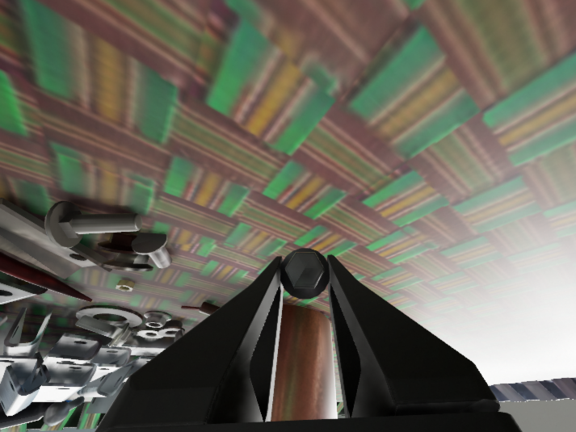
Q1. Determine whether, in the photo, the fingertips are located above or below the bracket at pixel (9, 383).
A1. above

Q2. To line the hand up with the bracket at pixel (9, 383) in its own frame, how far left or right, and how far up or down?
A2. 27.4cm to the left, 15.0cm down

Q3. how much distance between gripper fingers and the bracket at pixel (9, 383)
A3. 31.3cm

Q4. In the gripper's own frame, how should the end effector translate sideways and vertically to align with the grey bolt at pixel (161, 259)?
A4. 9.8cm to the left, 1.7cm down

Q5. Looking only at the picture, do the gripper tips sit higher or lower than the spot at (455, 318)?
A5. higher

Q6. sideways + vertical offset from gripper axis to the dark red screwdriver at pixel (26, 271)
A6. 19.5cm to the left, 2.7cm down

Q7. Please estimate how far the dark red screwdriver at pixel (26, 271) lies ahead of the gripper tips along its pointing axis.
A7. 2.8cm

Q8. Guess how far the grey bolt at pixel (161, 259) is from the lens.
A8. 14.5cm

